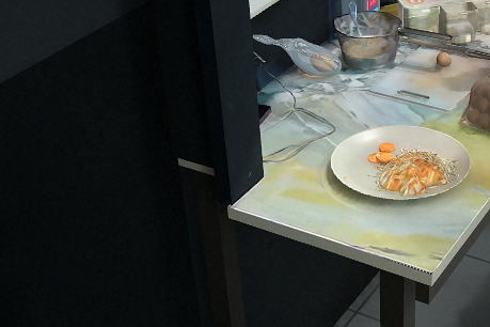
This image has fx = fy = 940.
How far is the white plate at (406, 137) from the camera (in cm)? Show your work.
Actual span ≈ 25.6 cm
Edge pixels: (330, 162), (470, 162)
Apparent span = 470 - 330 = 140 px
Depth = focal length · actual span / apparent span = 940 · 25.6 / 140 = 171.9 cm
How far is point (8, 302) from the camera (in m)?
1.55
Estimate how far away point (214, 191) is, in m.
1.89
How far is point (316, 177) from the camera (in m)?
1.75
